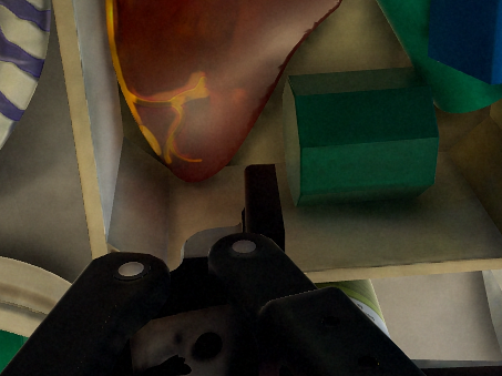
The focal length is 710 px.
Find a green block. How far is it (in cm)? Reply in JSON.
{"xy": [393, 141], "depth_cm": 19.5}
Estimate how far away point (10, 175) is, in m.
0.239
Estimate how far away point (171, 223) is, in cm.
21.1
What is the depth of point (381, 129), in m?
0.196
